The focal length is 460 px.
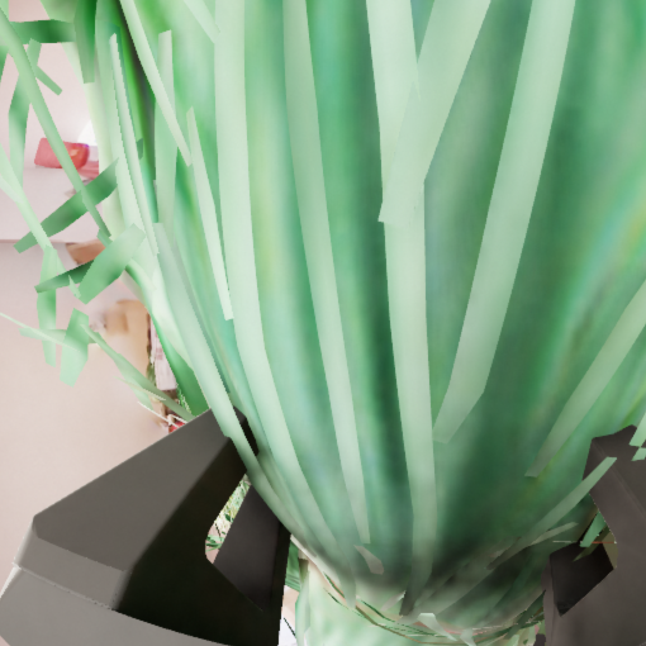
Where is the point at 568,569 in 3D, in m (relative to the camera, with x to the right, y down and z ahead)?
(0.048, 0.055, 0.078)

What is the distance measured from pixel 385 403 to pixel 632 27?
6.0 centimetres

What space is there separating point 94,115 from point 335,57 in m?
0.047

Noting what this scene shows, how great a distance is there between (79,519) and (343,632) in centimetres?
12.1

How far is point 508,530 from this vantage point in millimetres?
73

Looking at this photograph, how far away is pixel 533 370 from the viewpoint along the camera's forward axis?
0.197 ft

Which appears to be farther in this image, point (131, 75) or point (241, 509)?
point (241, 509)

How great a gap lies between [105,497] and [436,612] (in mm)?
89

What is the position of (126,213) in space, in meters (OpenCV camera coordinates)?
(-0.032, -0.016, 0.067)

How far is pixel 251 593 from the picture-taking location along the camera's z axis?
0.089 m

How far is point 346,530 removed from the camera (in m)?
0.084

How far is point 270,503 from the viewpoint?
86 mm

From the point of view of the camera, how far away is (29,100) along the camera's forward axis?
2.20 inches

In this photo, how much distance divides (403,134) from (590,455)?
0.057 meters

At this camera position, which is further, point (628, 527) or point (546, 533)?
point (546, 533)

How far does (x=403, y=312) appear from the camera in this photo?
0.163ft

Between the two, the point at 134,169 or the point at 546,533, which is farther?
the point at 546,533

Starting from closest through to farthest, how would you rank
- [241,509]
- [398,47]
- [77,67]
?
1. [398,47]
2. [77,67]
3. [241,509]

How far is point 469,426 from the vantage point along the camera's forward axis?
0.214 feet

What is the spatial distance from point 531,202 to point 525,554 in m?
0.074

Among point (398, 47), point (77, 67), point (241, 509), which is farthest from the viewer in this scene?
point (241, 509)

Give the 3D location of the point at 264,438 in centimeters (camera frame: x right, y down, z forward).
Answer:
(-1.0, 2.0, 7.6)

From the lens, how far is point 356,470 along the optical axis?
0.219ft
